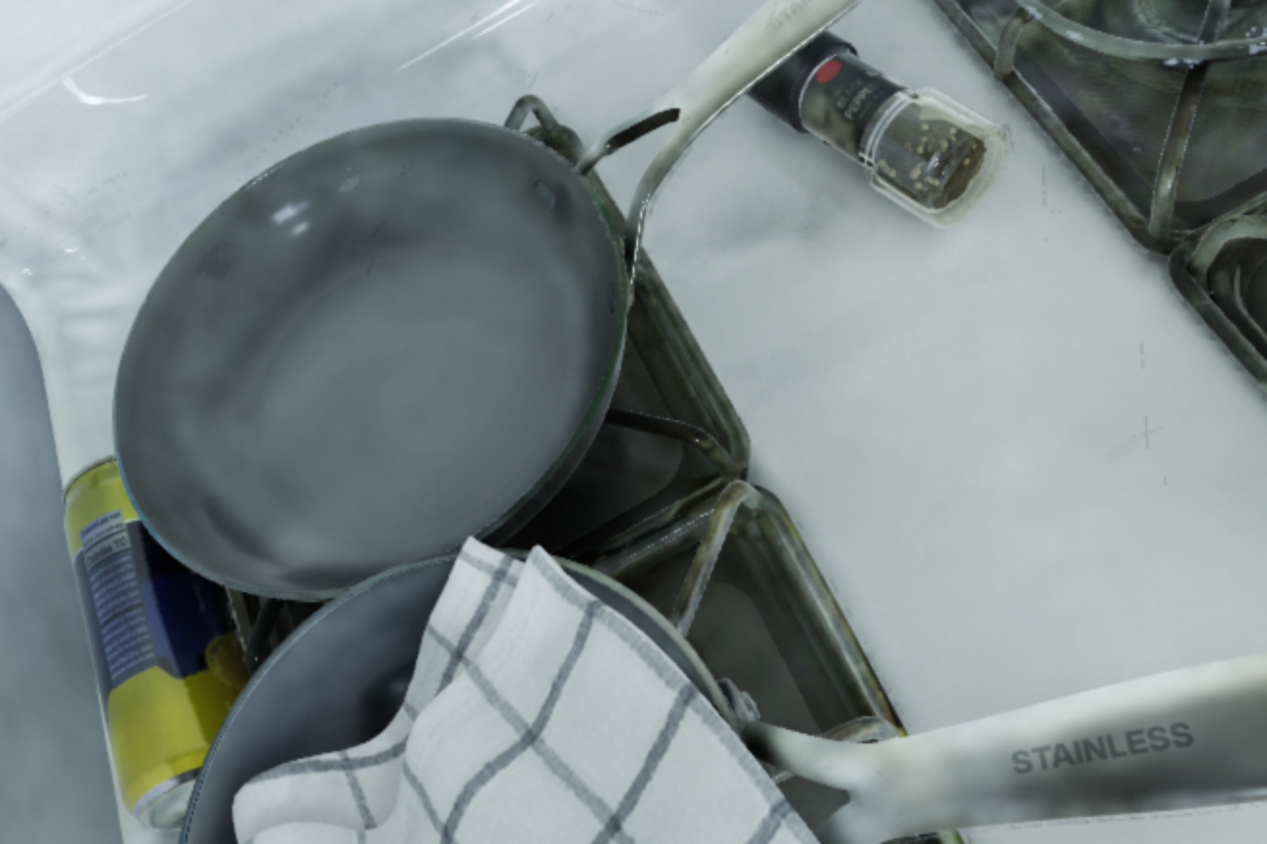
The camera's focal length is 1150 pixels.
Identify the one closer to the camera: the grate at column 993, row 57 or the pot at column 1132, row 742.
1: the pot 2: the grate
1: the pot
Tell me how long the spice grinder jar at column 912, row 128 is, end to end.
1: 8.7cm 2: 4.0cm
1: 8.7cm
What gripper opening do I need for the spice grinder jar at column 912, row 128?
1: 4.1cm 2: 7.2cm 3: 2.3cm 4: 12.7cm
1: 4.1cm
